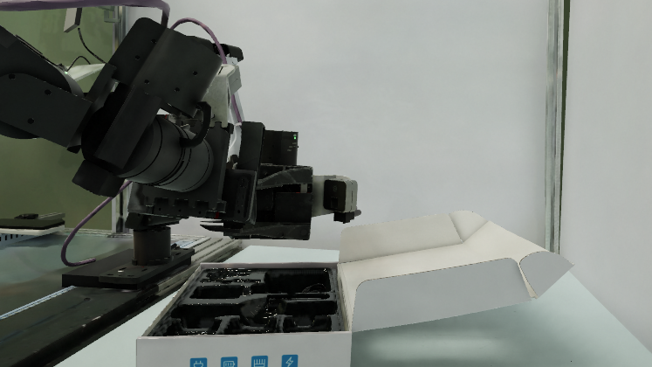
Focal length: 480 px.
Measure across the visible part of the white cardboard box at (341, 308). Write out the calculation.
True size: about 45.0 cm
Endpoints: (136, 359), (560, 256)
Size in the image = sqrt((560 - 136)^2 + (359 - 256)^2) = 436 px
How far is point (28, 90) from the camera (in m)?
0.32
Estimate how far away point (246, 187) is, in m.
0.47
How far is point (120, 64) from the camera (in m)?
0.36
